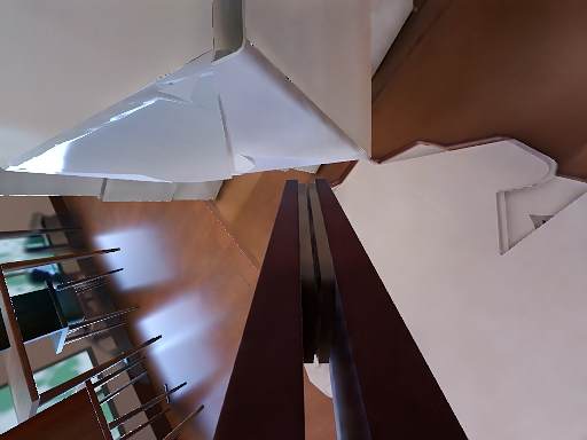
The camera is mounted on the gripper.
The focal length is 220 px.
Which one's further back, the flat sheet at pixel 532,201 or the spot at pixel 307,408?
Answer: spot at pixel 307,408
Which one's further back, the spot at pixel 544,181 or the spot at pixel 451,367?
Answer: spot at pixel 451,367
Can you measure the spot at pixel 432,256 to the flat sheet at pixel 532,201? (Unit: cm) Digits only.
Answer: 7.5
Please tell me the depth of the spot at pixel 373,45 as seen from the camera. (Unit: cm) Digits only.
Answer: 17.2
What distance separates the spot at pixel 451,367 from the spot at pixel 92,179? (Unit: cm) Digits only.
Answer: 34.8
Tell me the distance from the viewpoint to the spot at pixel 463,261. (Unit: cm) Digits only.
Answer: 17.5
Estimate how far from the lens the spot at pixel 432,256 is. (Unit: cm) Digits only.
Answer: 18.6
